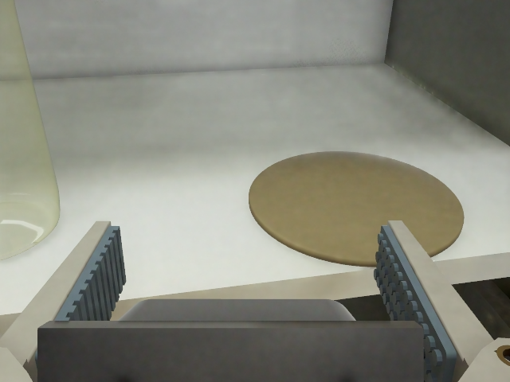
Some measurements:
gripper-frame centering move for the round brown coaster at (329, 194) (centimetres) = right: 3.7; down: 2.0
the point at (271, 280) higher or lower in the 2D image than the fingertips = lower
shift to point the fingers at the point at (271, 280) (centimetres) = right: 0.8; down: 3.0
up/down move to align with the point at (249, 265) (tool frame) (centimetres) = down: 2.9
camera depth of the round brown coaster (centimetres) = 23.8
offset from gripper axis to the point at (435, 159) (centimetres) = right: 10.3; down: 1.9
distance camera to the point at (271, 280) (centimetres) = 18.9
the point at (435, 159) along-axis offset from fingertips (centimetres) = 12.3
